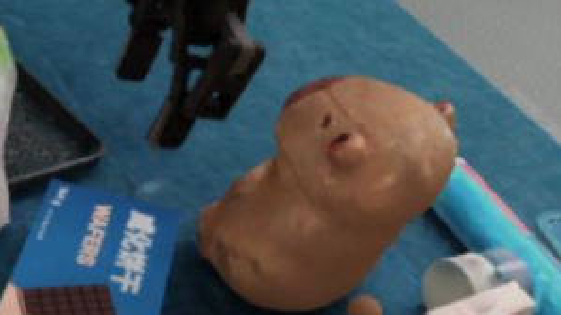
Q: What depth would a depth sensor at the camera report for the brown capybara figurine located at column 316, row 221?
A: 586mm
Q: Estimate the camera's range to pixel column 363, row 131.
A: 569mm
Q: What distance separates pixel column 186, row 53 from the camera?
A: 535mm
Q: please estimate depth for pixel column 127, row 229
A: 627mm
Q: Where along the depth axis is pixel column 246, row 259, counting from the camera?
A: 617mm
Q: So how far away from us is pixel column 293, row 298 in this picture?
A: 629mm
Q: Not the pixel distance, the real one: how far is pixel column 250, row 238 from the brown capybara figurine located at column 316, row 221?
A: 53mm
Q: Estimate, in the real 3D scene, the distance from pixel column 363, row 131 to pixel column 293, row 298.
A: 136mm
